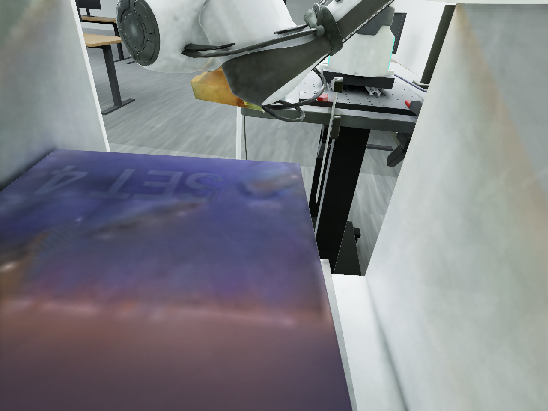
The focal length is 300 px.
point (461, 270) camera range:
20.0cm
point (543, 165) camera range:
14.6cm
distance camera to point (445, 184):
22.4cm
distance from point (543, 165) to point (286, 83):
25.3cm
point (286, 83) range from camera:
33.8cm
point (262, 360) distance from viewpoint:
9.9cm
